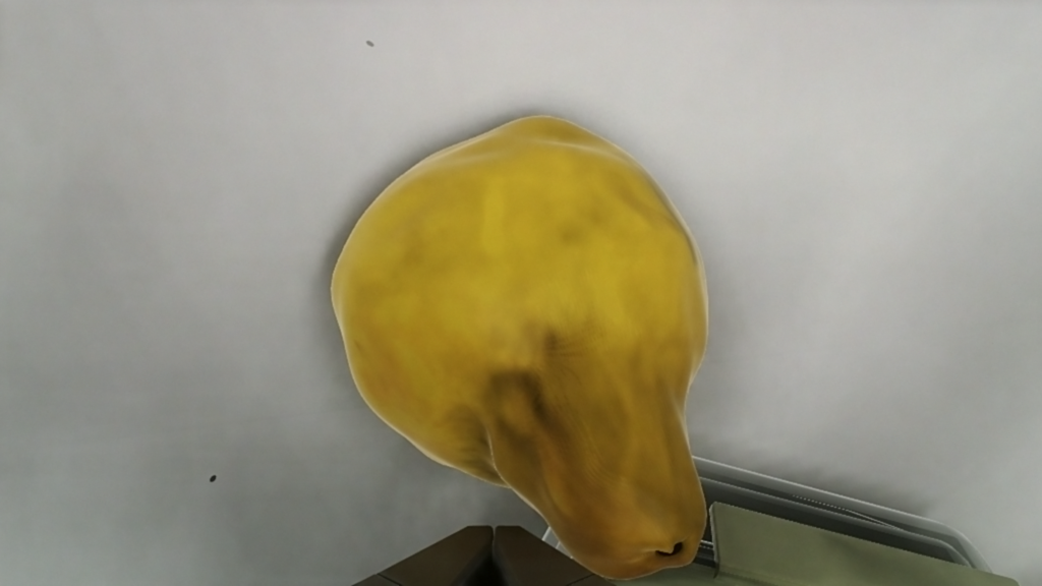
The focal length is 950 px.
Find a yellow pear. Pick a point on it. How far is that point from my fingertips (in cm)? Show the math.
Where the fingertips would meet: at (496, 547), depth ≈ 14.9 cm
Yellow pear: at (496, 318), depth ≈ 15.9 cm
Ahead = object depth - fingertip depth = 15.9 - 14.9 = 1.0 cm
Right of the fingertips ≈ 0.0 cm
Down from the fingertips ≈ -3.5 cm
Distance = √(ahead² + right² + down²) = √(1.0² + 0.0² + (-3.5)²) = 3.6 cm
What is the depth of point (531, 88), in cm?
19.9
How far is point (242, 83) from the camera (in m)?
0.20
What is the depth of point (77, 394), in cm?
24.4
